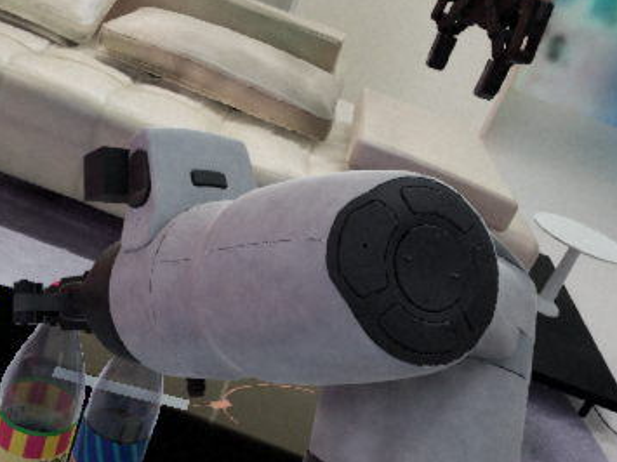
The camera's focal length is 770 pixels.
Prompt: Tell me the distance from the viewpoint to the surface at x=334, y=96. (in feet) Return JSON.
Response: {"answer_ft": 7.9}

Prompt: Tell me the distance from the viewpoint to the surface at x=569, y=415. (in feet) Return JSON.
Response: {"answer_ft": 7.0}

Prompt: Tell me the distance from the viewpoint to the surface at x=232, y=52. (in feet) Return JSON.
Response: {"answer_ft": 7.5}

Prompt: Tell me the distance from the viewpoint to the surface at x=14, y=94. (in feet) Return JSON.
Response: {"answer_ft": 6.2}

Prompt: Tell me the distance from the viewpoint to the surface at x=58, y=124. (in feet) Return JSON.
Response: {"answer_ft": 6.2}

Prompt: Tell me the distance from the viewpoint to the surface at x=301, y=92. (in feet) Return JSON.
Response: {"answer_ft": 7.4}

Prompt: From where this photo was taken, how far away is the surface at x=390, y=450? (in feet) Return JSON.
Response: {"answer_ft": 1.1}

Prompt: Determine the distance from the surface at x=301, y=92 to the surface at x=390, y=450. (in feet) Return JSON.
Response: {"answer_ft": 6.6}

